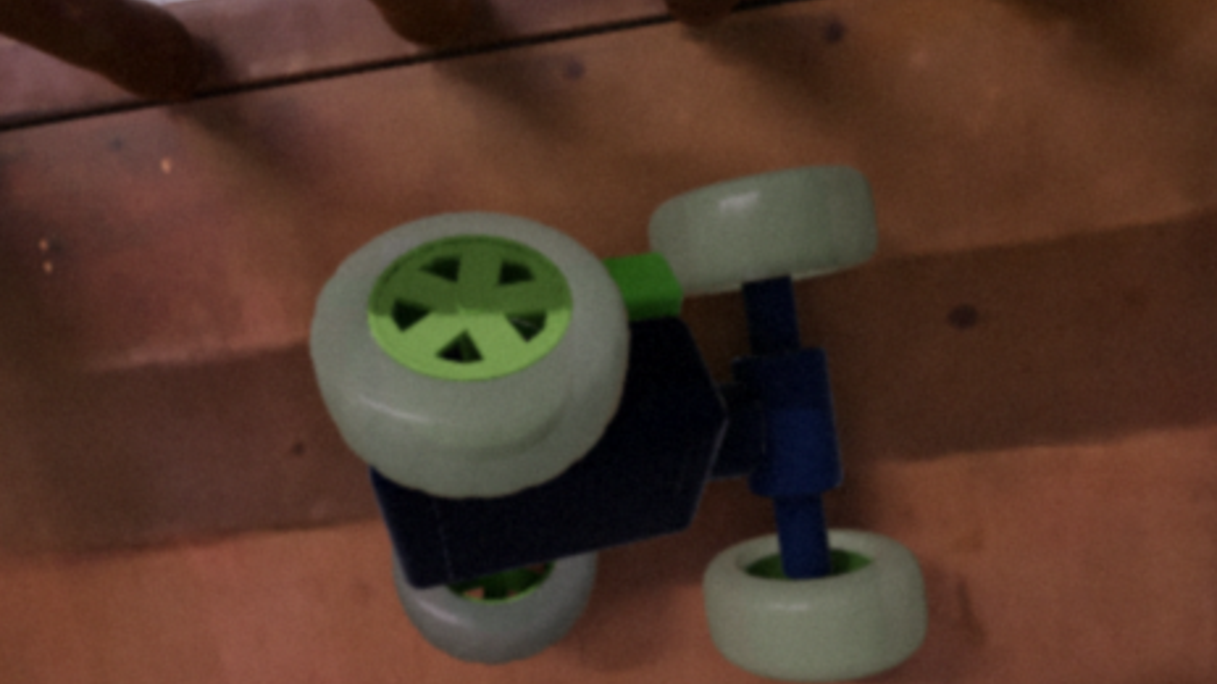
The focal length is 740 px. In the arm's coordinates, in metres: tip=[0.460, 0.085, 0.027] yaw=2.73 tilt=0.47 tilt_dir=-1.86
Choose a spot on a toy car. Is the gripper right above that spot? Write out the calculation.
Toy car: pixel (516, 401)
Where the gripper would land: (628, 476)
Gap right in the picture ≈ -0.022 m
Gap up in the picture ≈ 0.030 m
Picture right, in the arm's axes = (cos(yaw), sin(yaw)) = (cos(2.73), sin(2.73)) = (-0.916, 0.400)
Picture up, in the arm's axes = (-sin(yaw), cos(yaw)) = (-0.400, -0.916)
Move = gap right × picture right + gap up × picture up = -0.022 × (-0.916, 0.400) + 0.030 × (-0.400, -0.916) = (0.008, -0.036) m
Target = tip + move = (0.460, 0.085) + (0.008, -0.036) = (0.468, 0.049) m
Length of the move = √(0.008² + (-0.036)²) = 0.037 m
Lined up (within 0.02 m)? 0.037 ≥ 0.02, so no
